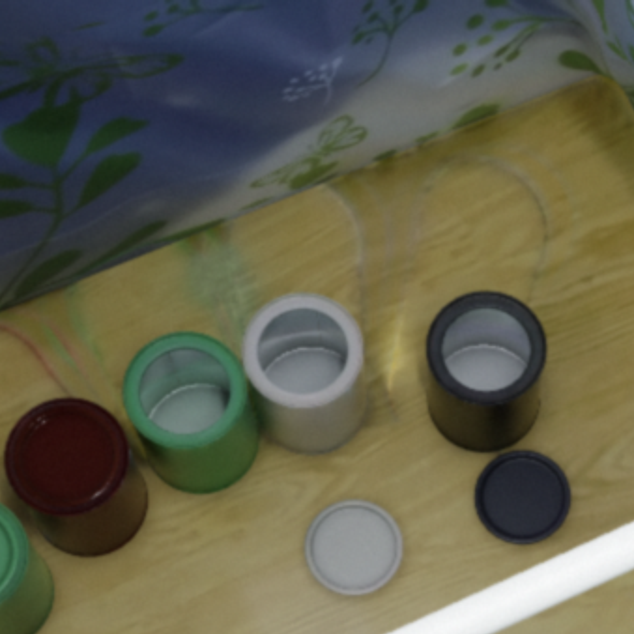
* **the white jar @ (302, 363) depth (from camera):** 2.17 m
* **estimated width of the white lid @ (346, 552):** 0.09 m
* **the dark red jar @ (120, 507) aperture needed:** 0.10 m
* **width (the black jar @ (470, 356)):** 0.10 m
* **gripper opening for the white jar @ (302, 363):** 0.10 m
